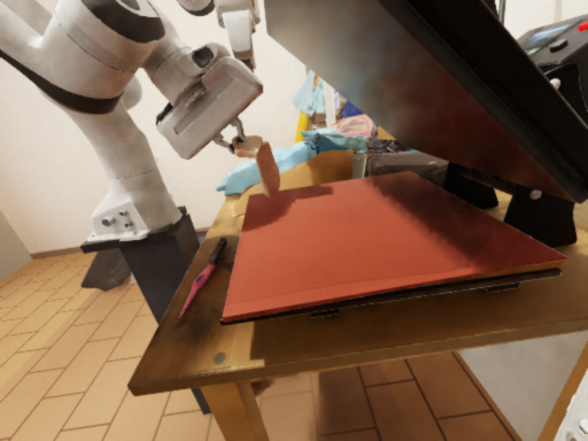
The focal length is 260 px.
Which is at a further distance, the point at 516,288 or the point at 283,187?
the point at 283,187

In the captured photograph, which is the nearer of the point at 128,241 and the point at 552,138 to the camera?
the point at 552,138

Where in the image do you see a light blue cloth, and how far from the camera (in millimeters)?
[338,140], 789 millimeters

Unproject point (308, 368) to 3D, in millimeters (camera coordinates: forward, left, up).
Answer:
(290, -16, -168)

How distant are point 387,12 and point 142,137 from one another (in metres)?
0.59

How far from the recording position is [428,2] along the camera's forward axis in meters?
0.16

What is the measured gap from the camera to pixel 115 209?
23.67 inches

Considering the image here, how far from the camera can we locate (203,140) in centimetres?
46.4

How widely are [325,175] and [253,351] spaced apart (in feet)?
1.63

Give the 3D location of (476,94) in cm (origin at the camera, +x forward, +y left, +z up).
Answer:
(19.7, -14.0, 9.7)

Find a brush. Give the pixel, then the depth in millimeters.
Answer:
(218, 252), 489 millimeters

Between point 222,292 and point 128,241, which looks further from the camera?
point 128,241

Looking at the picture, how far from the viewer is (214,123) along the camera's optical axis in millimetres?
448

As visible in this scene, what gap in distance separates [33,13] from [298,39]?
50.3cm

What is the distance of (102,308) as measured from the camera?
158.4cm

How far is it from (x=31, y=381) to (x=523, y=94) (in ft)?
6.21

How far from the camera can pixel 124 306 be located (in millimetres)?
1575

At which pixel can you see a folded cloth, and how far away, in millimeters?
[272,182], 501 millimeters

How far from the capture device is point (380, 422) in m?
0.85

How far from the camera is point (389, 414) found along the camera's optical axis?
864 millimetres
